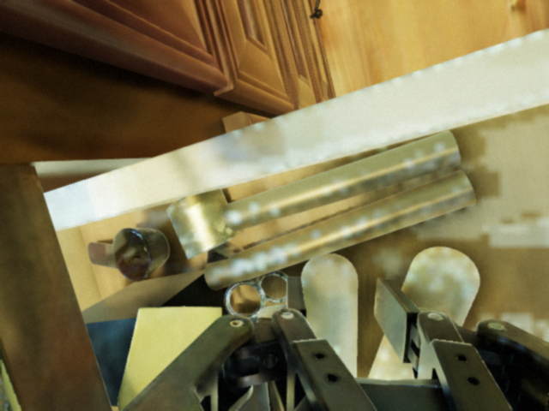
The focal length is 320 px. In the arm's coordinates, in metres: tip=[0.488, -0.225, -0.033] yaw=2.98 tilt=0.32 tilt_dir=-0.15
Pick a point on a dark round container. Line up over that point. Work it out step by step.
Dark round container: at (135, 265)
Where the gripper would land: (339, 284)
Gap right in the image ≈ -0.129 m
Gap up in the image ≈ -0.003 m
Image right, in the arm's axes = (cos(yaw), sin(yaw)) = (cos(2.98), sin(2.98)) = (-0.987, 0.161)
Image up, in the arm's axes = (-sin(yaw), cos(yaw)) = (-0.161, -0.987)
Move = gap right × image right + gap up × image up = -0.129 × (-0.987, 0.161) + (-0.003) × (-0.161, -0.987) = (0.128, -0.018) m
New position = tip + move = (0.488, -0.225) + (0.128, -0.018) = (0.616, -0.243) m
Length of the move = √(0.128² + (-0.018)²) = 0.129 m
Lined up before the move (within 0.02 m)? 0.129 ≥ 0.02, so no
